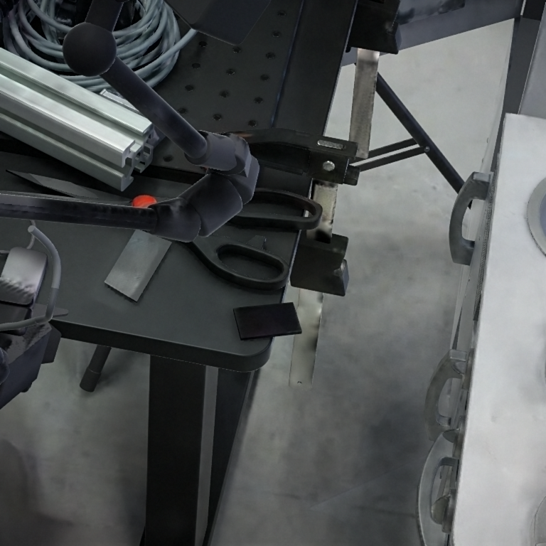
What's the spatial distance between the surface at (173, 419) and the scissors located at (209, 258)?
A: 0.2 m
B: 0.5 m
B
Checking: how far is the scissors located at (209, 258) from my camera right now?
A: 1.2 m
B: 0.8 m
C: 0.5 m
A
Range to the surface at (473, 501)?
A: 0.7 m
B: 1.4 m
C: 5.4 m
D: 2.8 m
B
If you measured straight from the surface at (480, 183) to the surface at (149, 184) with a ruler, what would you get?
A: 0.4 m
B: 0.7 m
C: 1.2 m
B
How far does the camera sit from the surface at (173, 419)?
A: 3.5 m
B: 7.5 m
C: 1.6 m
C
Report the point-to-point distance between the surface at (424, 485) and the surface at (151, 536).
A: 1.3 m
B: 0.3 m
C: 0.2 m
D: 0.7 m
B
